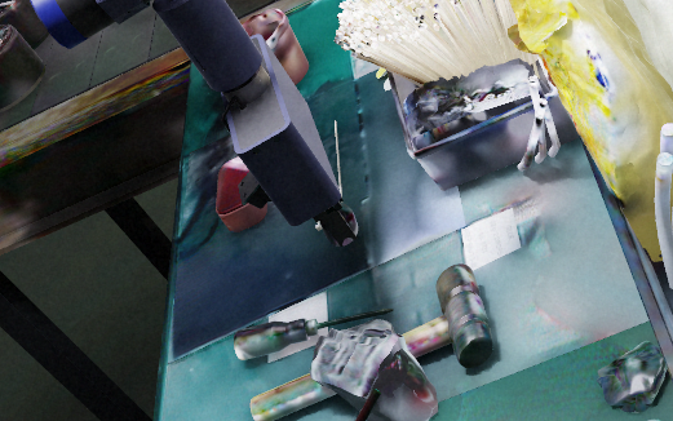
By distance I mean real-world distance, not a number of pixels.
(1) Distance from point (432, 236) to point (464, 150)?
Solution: 83 millimeters.
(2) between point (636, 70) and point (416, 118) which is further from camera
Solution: Point (416, 118).
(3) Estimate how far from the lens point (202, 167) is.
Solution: 1207 millimeters.
